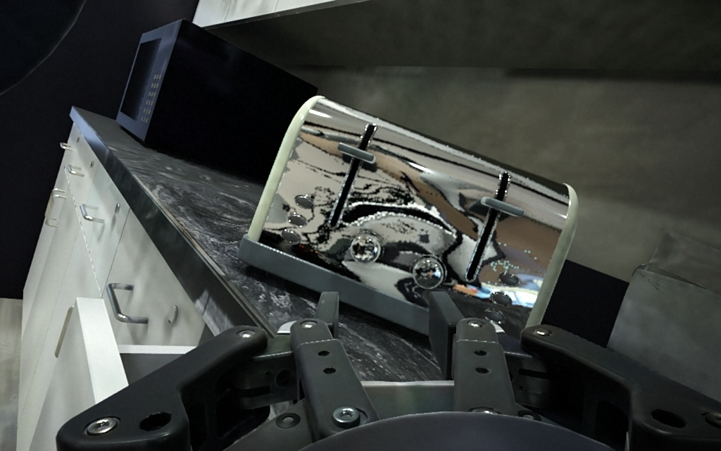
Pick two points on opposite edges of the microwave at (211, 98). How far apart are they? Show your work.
Actual span: about 33.4 cm
Endpoints: (182, 154), (238, 46)
Span in the image = sqrt((238 - 182)^2 + (154 - 46)^2) = 122 px
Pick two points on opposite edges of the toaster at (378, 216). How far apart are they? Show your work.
Actual span: about 25.5 cm
Endpoints: (268, 177), (556, 281)
Span in the image = sqrt((556 - 268)^2 + (281 - 177)^2) = 306 px
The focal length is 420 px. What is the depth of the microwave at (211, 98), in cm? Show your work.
Depth = focal length * actual span / span in the image = 420 * 33.4 / 122 = 115.0 cm
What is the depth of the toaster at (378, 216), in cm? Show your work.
Depth = focal length * actual span / span in the image = 420 * 25.5 / 306 = 35.0 cm
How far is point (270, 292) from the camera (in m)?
0.35
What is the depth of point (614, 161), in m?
0.72
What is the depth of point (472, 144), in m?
0.94
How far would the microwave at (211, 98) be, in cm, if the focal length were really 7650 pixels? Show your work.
Depth = focal length * actual span / span in the image = 7650 * 33.4 / 122 = 2094.3 cm
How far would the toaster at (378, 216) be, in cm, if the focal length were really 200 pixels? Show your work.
Depth = focal length * actual span / span in the image = 200 * 25.5 / 306 = 16.7 cm
